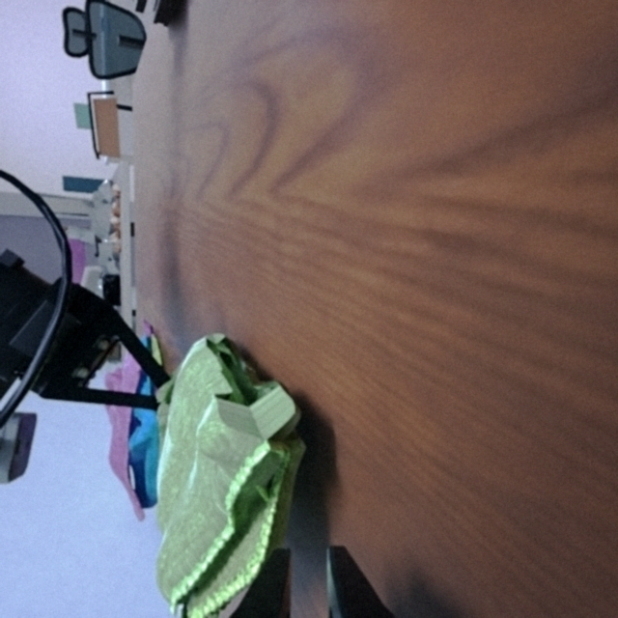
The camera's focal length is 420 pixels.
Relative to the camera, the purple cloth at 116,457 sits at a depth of 0.62 m.
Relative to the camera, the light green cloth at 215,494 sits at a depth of 0.17 m.
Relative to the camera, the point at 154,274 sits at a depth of 0.73 m.
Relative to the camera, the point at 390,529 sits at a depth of 0.15 m.
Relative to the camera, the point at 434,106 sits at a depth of 0.12 m.
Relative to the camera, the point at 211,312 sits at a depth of 0.37 m.
